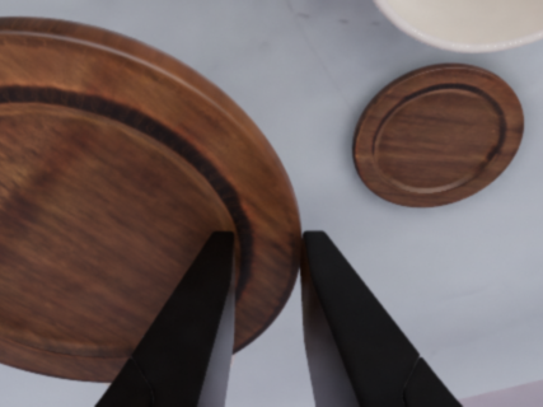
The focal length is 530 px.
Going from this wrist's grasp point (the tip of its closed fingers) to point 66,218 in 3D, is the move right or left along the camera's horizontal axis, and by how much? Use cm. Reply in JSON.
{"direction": "left", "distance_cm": 3.7}

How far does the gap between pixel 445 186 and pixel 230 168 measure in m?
0.250

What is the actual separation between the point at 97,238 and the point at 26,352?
0.042m

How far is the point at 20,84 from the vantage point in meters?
0.080

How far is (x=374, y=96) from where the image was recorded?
0.283m

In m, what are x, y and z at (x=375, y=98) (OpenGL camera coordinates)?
(0.054, 0.054, -0.279)

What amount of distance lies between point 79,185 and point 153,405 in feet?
0.151

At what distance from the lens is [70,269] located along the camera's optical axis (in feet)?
0.356

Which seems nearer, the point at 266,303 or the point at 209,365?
the point at 209,365

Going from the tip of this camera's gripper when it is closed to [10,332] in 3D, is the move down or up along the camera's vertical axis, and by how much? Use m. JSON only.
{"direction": "down", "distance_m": 0.020}

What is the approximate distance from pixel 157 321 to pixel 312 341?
2.8cm

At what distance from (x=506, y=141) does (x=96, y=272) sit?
25.2cm

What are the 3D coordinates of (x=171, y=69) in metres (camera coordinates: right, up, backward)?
(-0.015, 0.020, -0.080)

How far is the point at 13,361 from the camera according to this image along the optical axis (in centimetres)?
12.6

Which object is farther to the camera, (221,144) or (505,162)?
(505,162)

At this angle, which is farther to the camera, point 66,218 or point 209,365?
point 66,218

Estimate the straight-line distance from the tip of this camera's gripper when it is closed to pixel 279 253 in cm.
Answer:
0.4

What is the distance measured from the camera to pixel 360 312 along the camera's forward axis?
0.080 meters

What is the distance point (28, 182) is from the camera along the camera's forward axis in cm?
9.4

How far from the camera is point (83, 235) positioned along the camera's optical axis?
0.103m

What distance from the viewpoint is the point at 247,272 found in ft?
0.350

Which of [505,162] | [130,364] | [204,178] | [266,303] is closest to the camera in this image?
[130,364]

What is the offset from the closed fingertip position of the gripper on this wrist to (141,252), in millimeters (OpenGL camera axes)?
(-24, -1, -1)

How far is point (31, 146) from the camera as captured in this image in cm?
9.0

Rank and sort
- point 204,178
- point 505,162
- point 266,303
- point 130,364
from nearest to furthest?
1. point 130,364
2. point 204,178
3. point 266,303
4. point 505,162

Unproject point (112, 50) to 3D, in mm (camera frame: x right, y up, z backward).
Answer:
(-23, 22, -77)
